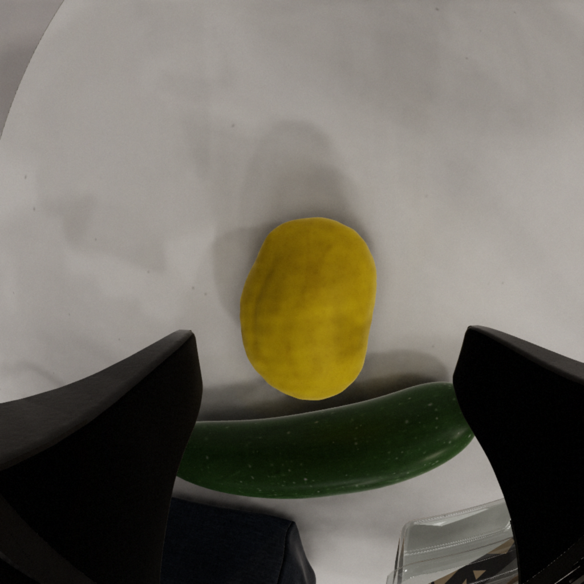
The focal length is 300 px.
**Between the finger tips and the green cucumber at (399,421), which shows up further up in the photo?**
The finger tips

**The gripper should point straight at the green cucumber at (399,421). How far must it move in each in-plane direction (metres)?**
Right: 0.031m; down: 0.038m

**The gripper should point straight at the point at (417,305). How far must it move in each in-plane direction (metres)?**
Right: 0.043m; up: 0.000m

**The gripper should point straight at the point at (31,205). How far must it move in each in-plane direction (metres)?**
Left: 0.180m; up: 0.055m

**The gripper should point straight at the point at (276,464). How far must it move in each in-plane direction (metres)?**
Left: 0.019m; down: 0.060m

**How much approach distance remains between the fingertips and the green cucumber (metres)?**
0.013m

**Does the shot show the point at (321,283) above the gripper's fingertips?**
Yes

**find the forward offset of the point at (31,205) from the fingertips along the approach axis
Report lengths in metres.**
0.074m

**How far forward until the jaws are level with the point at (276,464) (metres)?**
0.012m

